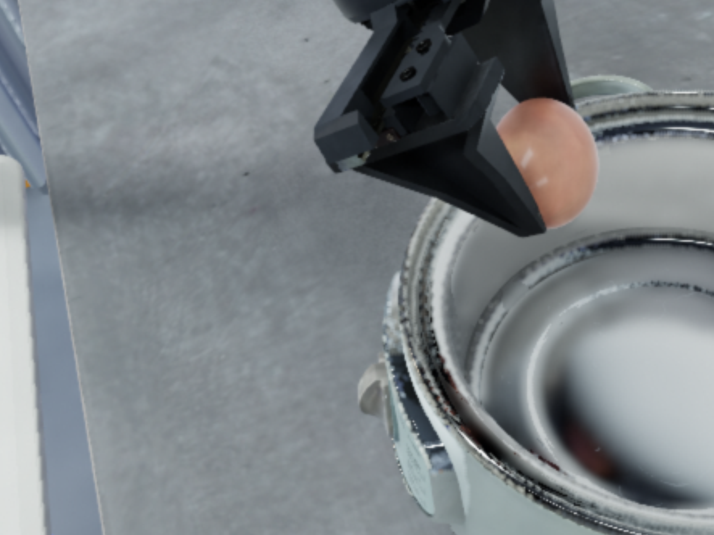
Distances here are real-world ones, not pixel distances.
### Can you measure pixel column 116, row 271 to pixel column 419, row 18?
In the real scene, pixel column 116, row 271 and pixel column 419, row 18 are separated by 389mm, point to point.

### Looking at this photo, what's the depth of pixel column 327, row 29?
The range from the camera to pixel column 327, row 29 is 751mm.

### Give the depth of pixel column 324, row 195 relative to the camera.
Pixel column 324, row 195 lies at roughly 601mm from the camera.

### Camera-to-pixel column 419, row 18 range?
The depth of pixel column 419, row 18 is 263mm.

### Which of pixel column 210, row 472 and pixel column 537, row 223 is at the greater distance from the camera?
Seen from the camera, of pixel column 210, row 472 and pixel column 537, row 223 the further one is pixel column 210, row 472.

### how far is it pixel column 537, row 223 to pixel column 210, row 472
The distance from pixel column 537, row 223 to pixel column 210, row 472 is 265mm.

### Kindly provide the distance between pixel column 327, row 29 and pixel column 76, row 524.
The distance of pixel column 327, row 29 from pixel column 76, row 524 is about 956mm.

